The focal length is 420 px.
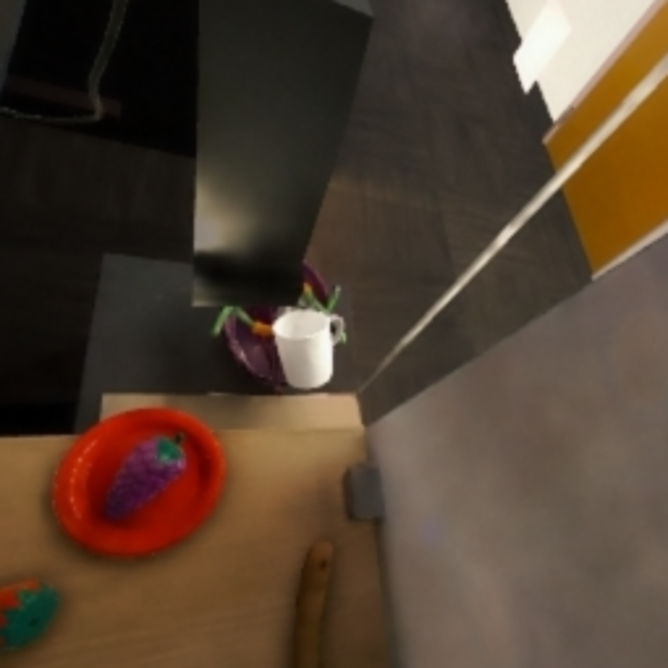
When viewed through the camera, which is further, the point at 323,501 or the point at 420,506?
the point at 323,501

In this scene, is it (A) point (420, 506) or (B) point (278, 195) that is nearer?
(B) point (278, 195)

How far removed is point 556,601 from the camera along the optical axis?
0.242 meters

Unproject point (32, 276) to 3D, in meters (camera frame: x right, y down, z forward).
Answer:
(-0.730, -0.134, 1.306)

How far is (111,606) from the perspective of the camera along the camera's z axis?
15.51 inches

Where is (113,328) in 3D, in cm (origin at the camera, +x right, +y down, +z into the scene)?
(-28.6, 0.1, 68.5)

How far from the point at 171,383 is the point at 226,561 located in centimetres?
30.5

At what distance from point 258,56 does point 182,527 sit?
0.431 metres

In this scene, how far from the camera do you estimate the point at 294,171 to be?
0.296ft

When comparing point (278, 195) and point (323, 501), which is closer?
point (278, 195)

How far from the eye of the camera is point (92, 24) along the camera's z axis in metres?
1.793

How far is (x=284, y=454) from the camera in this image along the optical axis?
19.05 inches

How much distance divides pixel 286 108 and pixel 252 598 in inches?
17.70

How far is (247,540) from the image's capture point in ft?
1.432

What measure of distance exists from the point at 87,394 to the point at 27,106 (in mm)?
1318

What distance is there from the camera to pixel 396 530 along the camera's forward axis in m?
0.440

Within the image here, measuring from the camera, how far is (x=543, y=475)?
26.1cm
